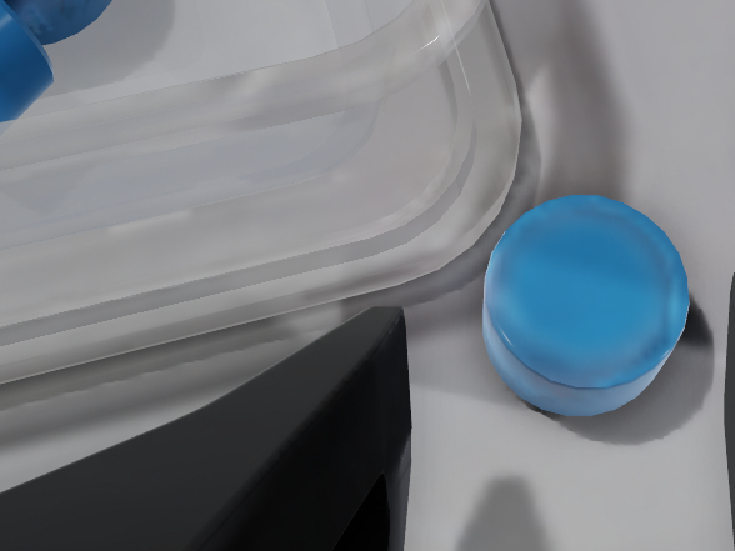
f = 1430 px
lateral offset of point (538, 307) from the gripper fingers (centimetres)?
=> 0.3 cm to the left
How far past the fingertips, in the pointing direction, is the short blue cylinder @ (569, 266) (centimetres)?
=> 2.0 cm
What's the remaining forward stroke to point (538, 307) (centimetres)?
=> 1.7 cm
